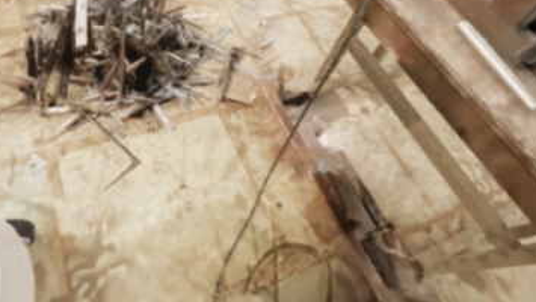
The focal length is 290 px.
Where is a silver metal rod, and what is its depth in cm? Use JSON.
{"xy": [500, 68], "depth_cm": 37.7}
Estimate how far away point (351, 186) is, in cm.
104.3
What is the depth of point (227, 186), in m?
1.032
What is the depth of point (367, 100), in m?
1.331
